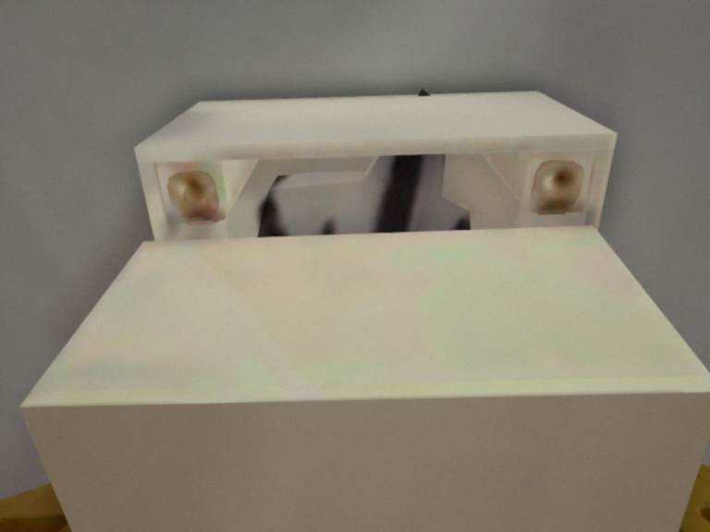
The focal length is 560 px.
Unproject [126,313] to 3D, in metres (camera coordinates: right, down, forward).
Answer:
(-0.028, 0.006, 0.067)

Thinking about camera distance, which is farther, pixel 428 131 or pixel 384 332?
pixel 428 131

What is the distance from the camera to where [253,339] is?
0.062m

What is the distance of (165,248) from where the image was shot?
0.082 metres

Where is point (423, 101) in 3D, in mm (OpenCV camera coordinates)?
(13, -31, 103)

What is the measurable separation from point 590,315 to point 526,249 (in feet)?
0.054

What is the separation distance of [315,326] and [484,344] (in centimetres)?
1.9

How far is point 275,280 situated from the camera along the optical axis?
0.073 meters

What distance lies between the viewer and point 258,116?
0.095m

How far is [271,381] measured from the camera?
0.181ft

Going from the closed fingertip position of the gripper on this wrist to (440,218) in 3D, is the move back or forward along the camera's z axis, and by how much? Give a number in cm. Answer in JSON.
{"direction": "forward", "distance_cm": 1.7}

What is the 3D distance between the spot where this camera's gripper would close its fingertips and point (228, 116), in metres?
0.065

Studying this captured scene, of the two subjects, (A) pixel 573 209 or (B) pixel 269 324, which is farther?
(A) pixel 573 209

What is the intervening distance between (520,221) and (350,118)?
0.150 feet

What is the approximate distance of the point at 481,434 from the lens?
0.177 feet

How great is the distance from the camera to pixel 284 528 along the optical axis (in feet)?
0.200

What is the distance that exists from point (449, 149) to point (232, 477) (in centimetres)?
5.1

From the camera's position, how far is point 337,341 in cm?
6.0

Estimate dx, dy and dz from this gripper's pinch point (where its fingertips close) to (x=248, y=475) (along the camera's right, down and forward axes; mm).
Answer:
(-14, -13, -37)

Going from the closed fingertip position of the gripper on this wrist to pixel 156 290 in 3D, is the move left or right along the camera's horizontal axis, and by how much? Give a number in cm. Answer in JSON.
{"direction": "left", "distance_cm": 2.9}

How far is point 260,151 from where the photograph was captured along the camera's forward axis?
0.078m

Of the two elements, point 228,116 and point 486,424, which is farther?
point 228,116

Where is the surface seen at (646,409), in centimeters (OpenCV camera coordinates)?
(2.7, 1.3, 5.2)

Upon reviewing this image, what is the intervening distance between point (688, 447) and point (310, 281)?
0.148ft

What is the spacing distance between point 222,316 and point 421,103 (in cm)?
5.7
